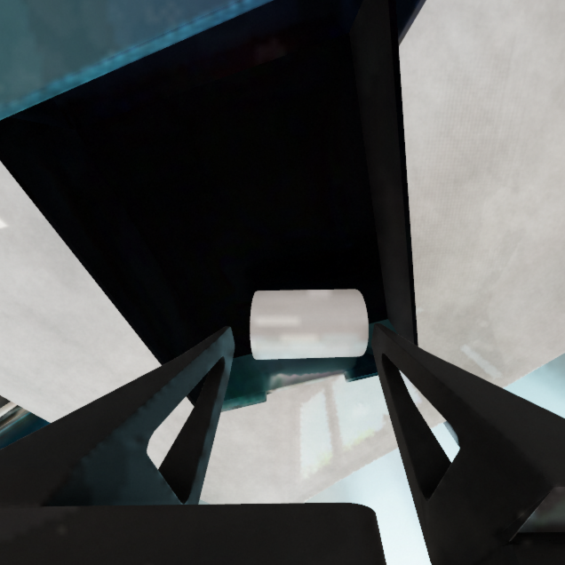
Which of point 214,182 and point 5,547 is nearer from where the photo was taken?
point 5,547

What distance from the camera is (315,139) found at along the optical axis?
0.102 meters

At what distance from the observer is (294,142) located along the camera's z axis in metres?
0.104

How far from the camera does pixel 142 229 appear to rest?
12.6cm

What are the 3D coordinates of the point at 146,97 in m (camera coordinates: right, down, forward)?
(-0.060, -0.084, 0.105)

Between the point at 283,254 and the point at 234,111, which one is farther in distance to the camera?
the point at 283,254

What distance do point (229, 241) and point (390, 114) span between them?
92mm

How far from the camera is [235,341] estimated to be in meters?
0.159

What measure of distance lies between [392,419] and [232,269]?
109 millimetres

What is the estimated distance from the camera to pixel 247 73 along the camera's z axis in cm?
9.4

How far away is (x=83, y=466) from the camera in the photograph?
0.146 ft

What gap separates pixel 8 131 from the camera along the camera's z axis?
0.272 feet

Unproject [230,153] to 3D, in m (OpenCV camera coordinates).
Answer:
(-0.023, -0.062, 0.107)

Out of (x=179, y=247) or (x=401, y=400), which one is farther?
(x=179, y=247)

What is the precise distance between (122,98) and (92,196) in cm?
4.7

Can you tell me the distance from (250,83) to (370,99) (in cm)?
5.1

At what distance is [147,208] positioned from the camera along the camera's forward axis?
0.121 meters
